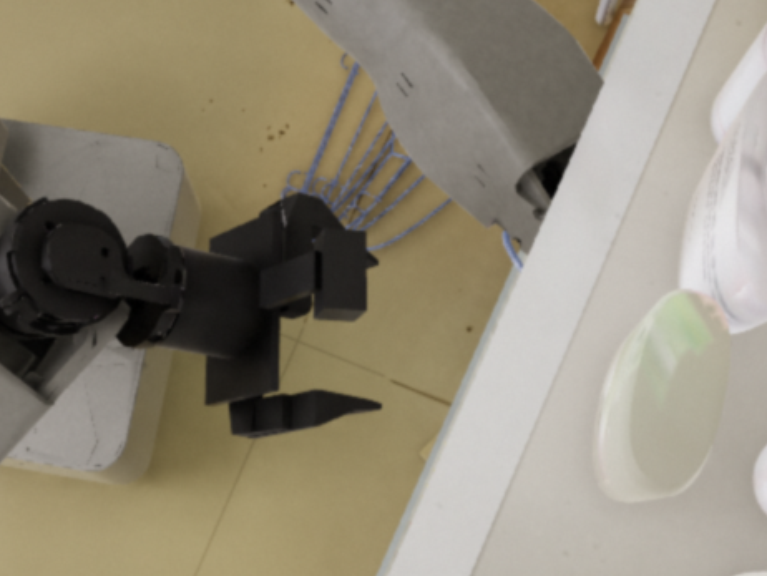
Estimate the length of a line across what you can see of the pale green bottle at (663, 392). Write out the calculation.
Actual size ≈ 8.0 cm
Edges: (636, 501), (689, 289)
Size in pixels = √((689 − 636)² + (501 − 289)²) = 219 px
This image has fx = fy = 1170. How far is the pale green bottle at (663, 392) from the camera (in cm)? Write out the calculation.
Distance = focal length × actual size / size in pixels = 1170 × 8.0 / 219 = 42.7 cm
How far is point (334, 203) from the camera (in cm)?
194.4
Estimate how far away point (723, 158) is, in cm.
43.1
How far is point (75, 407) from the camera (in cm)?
166.2
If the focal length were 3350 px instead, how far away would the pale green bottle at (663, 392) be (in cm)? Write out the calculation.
Distance = focal length × actual size / size in pixels = 3350 × 8.0 / 219 = 122.4 cm
